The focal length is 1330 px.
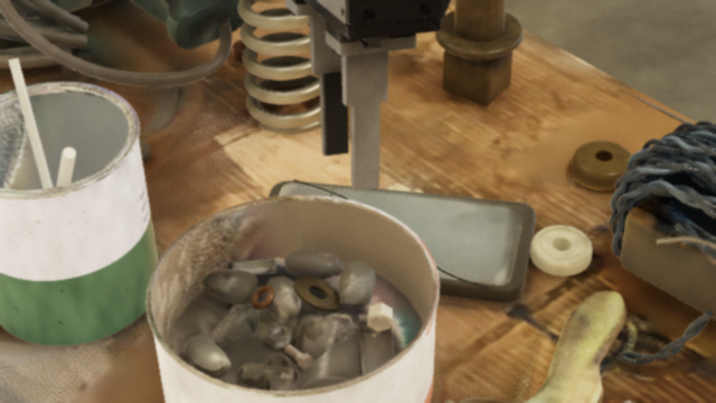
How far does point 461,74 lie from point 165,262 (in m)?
0.297

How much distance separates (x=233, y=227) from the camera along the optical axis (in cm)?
74.0

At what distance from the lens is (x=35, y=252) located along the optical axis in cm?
70.8

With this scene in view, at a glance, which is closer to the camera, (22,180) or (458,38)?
(22,180)

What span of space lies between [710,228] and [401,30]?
0.802ft

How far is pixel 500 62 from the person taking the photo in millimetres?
908

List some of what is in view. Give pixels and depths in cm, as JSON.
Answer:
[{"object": "grey cord", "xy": [57, 55], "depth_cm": 86.1}, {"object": "grey steel coil spring", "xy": [266, 19], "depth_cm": 84.8}, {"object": "wide paint brush", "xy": [591, 344], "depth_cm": 72.6}, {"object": "cream round disc", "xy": [563, 237], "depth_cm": 80.0}, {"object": "rod", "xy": [44, 168], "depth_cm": 75.8}, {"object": "brown flanged cylinder", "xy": [472, 33], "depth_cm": 88.9}]

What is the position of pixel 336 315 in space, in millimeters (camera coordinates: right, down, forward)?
(-12, 61, 712)

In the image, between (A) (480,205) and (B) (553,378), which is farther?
(A) (480,205)

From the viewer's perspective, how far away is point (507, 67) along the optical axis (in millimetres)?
921

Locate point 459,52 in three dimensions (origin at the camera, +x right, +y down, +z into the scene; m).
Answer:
(0.067, -0.100, 0.887)

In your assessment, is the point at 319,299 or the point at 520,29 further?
the point at 520,29

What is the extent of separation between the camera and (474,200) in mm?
825

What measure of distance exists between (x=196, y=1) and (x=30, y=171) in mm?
185

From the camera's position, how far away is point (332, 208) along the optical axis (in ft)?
2.430

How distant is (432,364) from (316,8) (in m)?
0.198

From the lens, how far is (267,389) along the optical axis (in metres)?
0.675

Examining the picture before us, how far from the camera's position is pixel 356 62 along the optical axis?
639mm
